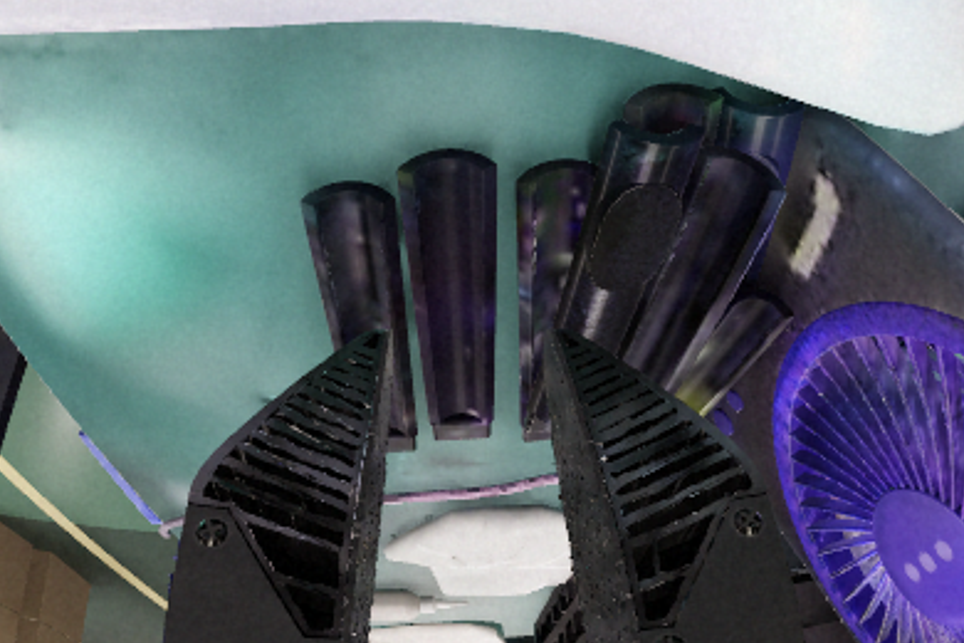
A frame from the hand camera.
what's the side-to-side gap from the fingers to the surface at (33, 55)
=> left by 9.6 cm
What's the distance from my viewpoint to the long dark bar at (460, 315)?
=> about 20.4 cm
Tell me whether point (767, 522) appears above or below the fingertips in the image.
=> below
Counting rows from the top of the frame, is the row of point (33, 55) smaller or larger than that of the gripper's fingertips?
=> smaller
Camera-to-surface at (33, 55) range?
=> about 14.3 cm
